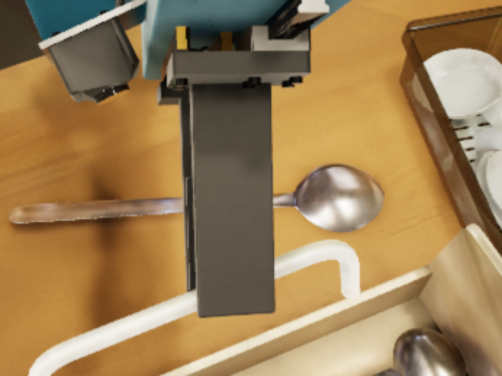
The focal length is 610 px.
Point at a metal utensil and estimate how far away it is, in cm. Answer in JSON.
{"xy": [348, 201], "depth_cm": 50.9}
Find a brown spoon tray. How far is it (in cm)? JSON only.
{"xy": [443, 169], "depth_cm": 52.6}
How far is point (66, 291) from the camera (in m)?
0.51
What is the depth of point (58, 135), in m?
0.60
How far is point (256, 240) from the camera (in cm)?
18.3
